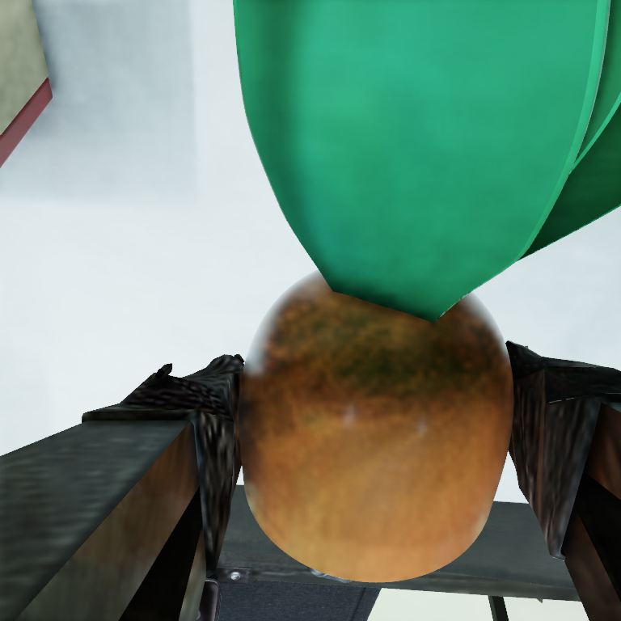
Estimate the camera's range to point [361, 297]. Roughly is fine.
7 centimeters
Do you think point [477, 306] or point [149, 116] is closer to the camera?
point [477, 306]
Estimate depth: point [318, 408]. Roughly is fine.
7 centimeters
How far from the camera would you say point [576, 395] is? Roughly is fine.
7 centimeters
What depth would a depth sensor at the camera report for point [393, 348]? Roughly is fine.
7 centimeters
